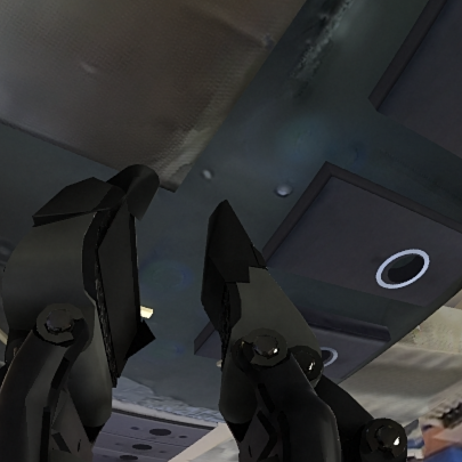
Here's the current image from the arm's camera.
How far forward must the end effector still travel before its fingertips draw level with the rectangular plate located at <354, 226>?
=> 0.023 m
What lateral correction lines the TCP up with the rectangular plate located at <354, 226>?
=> 0.069 m to the right
